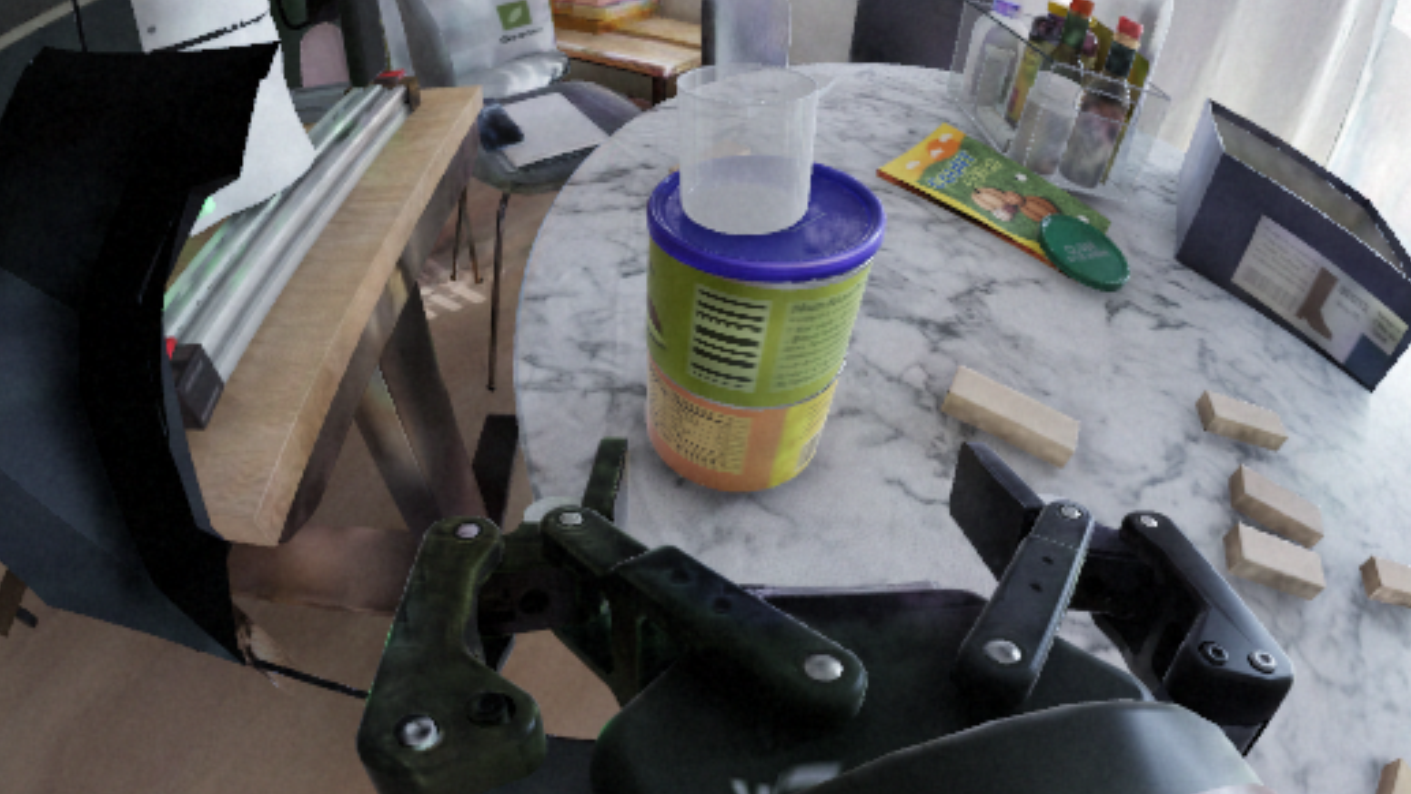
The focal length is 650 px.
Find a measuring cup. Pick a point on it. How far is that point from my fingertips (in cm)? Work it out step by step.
Where the fingertips would meet: pixel (790, 449), depth ≈ 17.6 cm
Measuring cup: pixel (757, 186), depth ≈ 19.5 cm
Ahead = object depth - fingertip depth = 19.5 - 17.6 = 1.9 cm
Right of the fingertips ≈ -0.7 cm
Down from the fingertips ≈ -8.0 cm
Straight-line distance = √(ahead² + right² + down²) = √(1.9² + (-0.7)² + (-8.0)²) = 8.3 cm
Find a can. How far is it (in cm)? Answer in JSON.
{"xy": [811, 320], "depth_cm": 21.3}
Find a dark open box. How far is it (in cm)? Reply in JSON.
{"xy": [1355, 301], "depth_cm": 35.5}
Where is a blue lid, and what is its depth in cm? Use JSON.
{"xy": [836, 211], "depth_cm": 22.4}
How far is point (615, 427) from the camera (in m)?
0.307
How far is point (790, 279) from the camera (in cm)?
19.7
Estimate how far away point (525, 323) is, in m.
0.355
